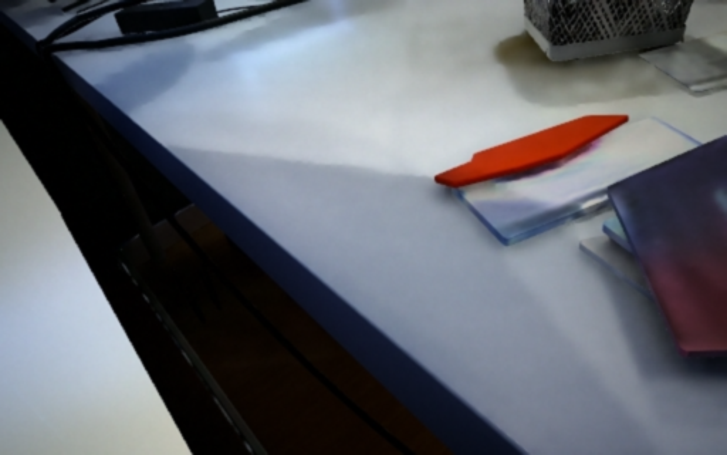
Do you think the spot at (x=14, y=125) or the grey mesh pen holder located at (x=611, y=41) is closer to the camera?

grey mesh pen holder located at (x=611, y=41)

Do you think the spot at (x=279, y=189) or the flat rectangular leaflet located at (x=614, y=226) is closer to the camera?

flat rectangular leaflet located at (x=614, y=226)

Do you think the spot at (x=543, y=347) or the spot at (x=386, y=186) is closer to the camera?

spot at (x=543, y=347)

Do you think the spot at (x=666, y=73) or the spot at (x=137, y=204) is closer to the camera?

spot at (x=666, y=73)

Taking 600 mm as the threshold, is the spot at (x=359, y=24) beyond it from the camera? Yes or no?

No

